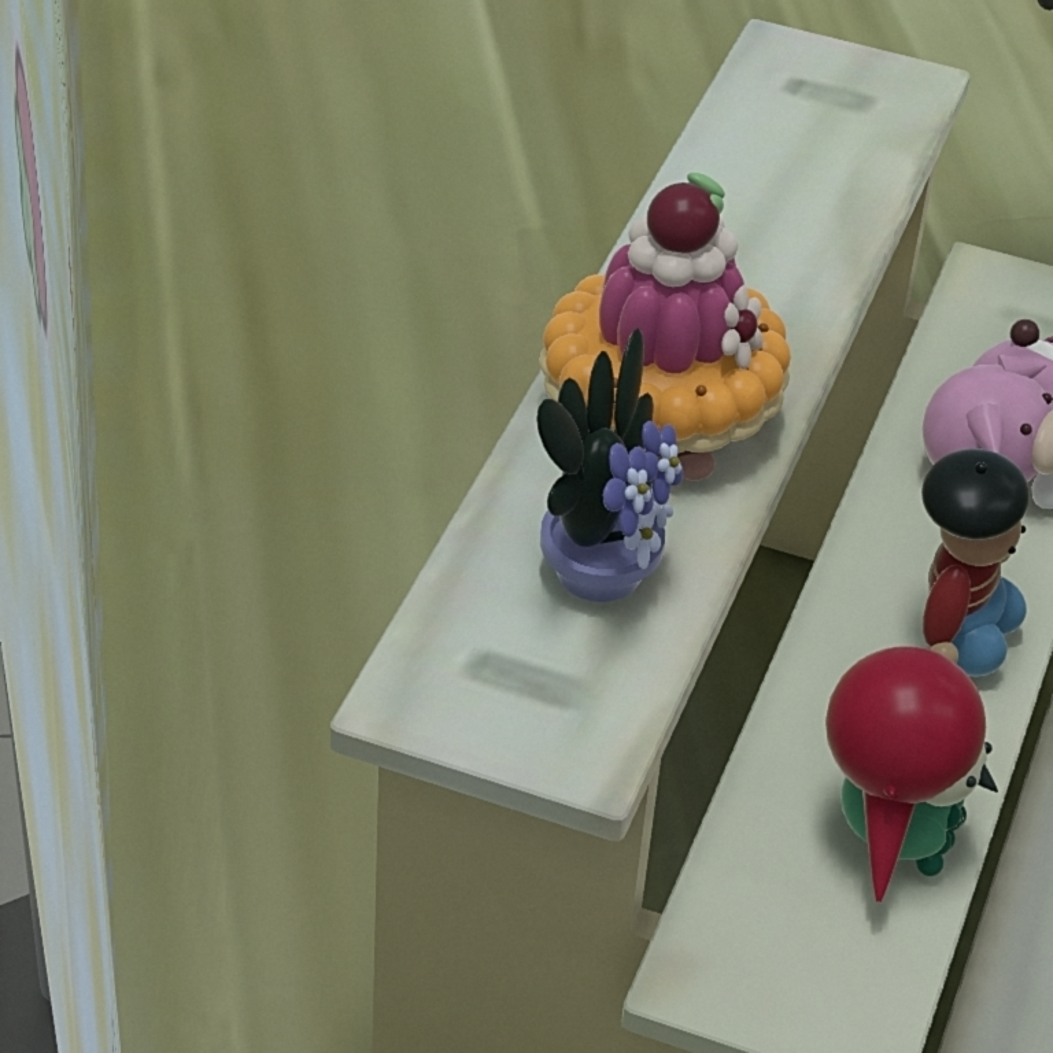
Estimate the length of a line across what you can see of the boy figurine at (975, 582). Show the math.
Real size ≈ 5.6 cm
Edges: (975, 448), (975, 675)
Size in pixels = 675 − 448 = 227 px
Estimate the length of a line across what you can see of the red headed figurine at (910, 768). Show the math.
Real size ≈ 3.5 cm
Edges: (843, 783), (992, 751)
Size in pixels = √((992 − 843)² + (783 − 751)²) = 152 px
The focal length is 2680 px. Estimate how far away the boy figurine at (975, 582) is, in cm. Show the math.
Depth = focal length × real size ÷ size in pixels = 2680 × 5.6 ÷ 227 = 66.1 cm
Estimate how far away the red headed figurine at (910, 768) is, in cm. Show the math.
Depth = focal length × real size ÷ size in pixels = 2680 × 3.5 ÷ 152 = 61.7 cm
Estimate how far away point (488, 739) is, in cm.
54.8
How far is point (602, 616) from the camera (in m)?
0.58
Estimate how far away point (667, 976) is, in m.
0.58
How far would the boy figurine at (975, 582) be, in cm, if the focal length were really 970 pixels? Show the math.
Depth = focal length × real size ÷ size in pixels = 970 × 5.6 ÷ 227 = 23.9 cm
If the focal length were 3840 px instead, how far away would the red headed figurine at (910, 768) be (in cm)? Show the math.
Depth = focal length × real size ÷ size in pixels = 3840 × 3.5 ÷ 152 = 88.4 cm
